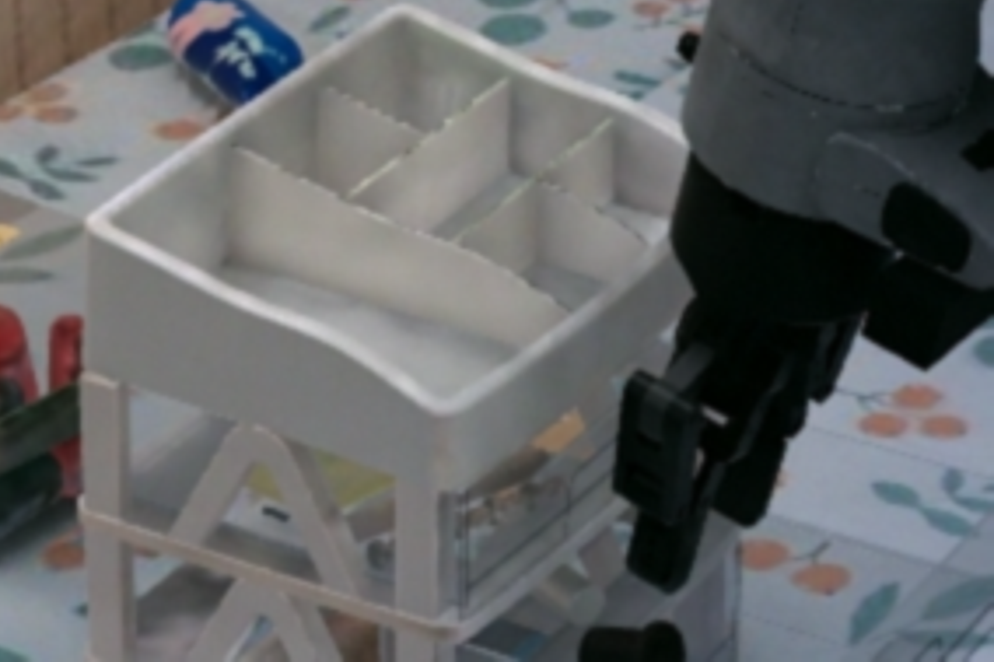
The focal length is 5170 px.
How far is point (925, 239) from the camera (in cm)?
164.5
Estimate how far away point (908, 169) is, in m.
1.64
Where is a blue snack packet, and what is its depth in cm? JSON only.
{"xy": [194, 22], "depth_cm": 243.2}
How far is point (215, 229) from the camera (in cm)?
187.1
